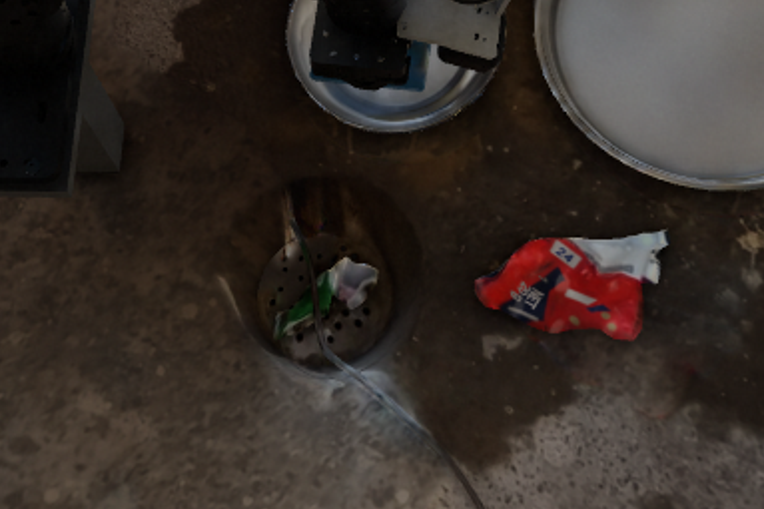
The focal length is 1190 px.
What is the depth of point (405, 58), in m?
0.793
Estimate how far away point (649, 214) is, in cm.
91.7
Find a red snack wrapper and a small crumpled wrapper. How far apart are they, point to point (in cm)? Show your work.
Red snack wrapper: at (551, 280), depth ≈ 90.6 cm
Small crumpled wrapper: at (340, 280), depth ≈ 97.6 cm
Offset in the image plane ≈ 15.8 cm
Depth offset = 97.6 - 90.6 = 7.0 cm
Straight-line distance = sqrt(offset in the image plane^2 + depth offset^2) = sqrt(15.8^2 + 7.0^2) = 17.3 cm
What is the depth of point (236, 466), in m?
0.885
